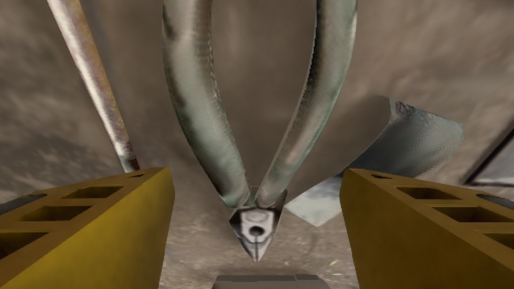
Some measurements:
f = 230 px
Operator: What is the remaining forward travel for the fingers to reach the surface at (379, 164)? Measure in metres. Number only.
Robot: 0.012
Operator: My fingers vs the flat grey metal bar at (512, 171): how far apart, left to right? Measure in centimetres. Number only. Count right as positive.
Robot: 12.3
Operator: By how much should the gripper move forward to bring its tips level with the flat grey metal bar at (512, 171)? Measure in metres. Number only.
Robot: 0.022
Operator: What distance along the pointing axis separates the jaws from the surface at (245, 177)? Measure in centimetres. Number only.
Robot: 1.6
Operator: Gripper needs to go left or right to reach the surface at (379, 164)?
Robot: right
